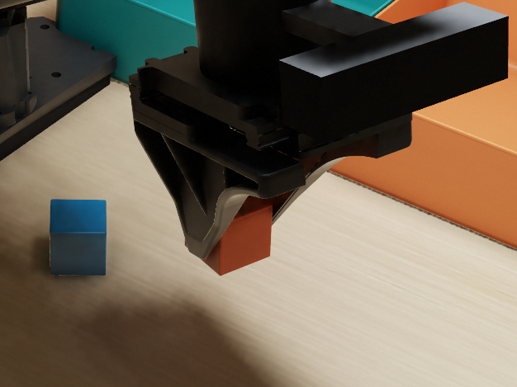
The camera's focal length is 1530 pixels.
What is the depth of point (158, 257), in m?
0.836
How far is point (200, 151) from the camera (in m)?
0.629
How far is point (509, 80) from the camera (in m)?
1.007
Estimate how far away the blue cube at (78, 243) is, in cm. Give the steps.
True span: about 4.1 cm
Edges: (78, 199), (78, 275)
Span in pixels = 275 - 199 = 76 px
Distance = focal length * true span / span in pixels = 1530 * 4.1 / 76 = 82.5 cm
